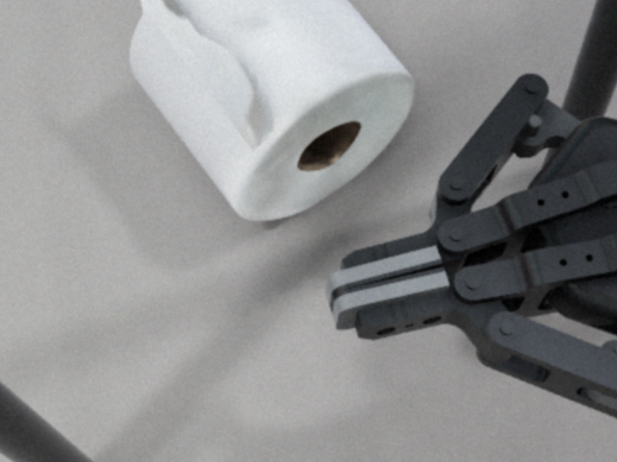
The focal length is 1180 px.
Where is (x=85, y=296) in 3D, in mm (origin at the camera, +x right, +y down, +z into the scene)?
(-123, 36, 657)

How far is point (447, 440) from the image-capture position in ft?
2.025

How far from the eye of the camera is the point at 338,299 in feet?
1.262

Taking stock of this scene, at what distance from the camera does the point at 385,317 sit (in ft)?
1.263

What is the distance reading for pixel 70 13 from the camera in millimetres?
726

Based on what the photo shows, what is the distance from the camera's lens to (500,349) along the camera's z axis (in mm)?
381

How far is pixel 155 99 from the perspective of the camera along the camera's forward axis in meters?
0.632

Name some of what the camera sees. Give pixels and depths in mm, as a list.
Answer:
- toilet paper roll [256, 113]: 562 mm

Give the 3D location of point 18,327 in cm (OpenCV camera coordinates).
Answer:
(-15.8, 5.3, 65.3)

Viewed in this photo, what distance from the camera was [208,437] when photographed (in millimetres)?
624

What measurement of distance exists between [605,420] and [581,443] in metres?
0.018

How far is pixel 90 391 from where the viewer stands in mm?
637
